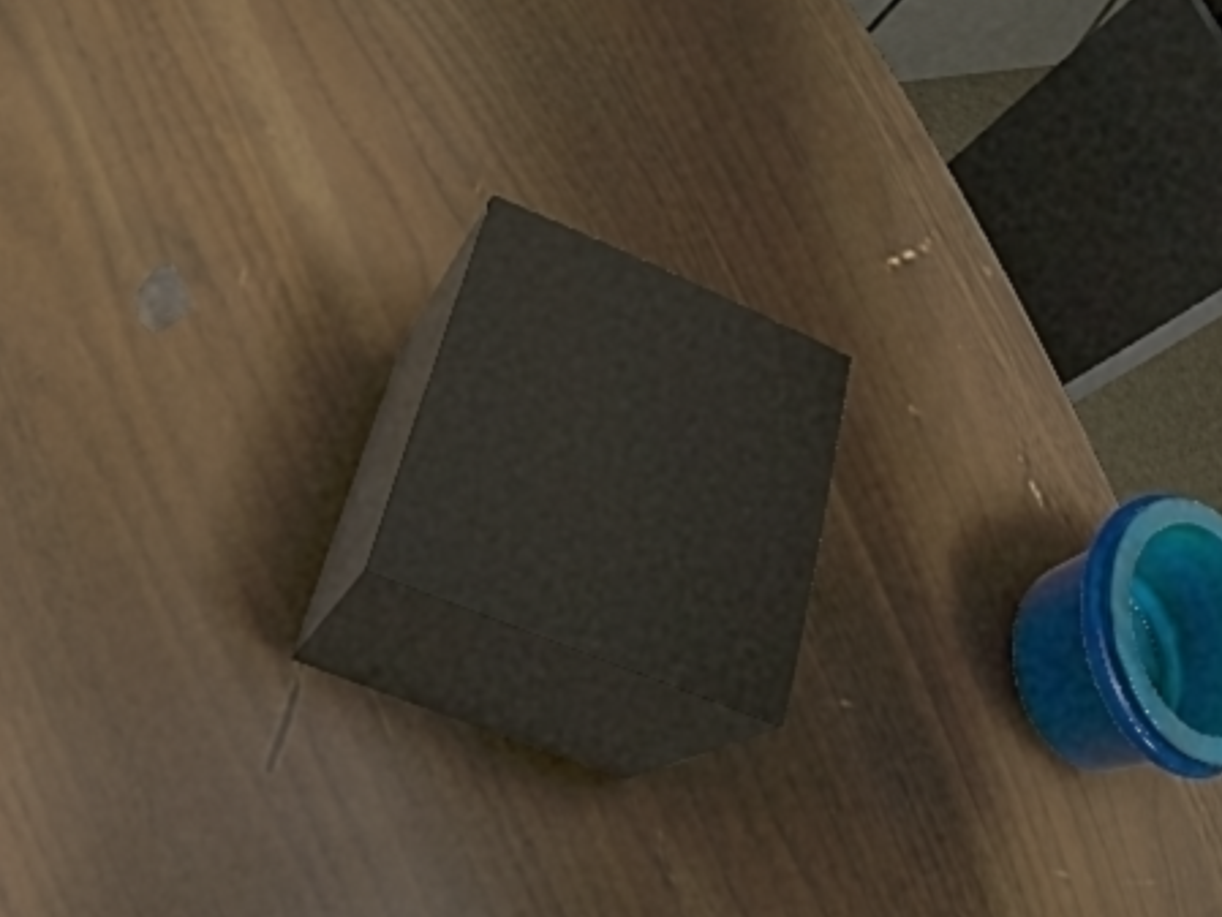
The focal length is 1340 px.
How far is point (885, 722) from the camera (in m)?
0.35
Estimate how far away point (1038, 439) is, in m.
0.40
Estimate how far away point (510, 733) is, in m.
0.31
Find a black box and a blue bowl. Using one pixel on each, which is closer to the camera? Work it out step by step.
Black box: at (556, 417), depth ≈ 25.8 cm
Blue bowl: at (1090, 676), depth ≈ 33.3 cm
Comparison: 25.8 < 33.3
Closer to the camera: black box
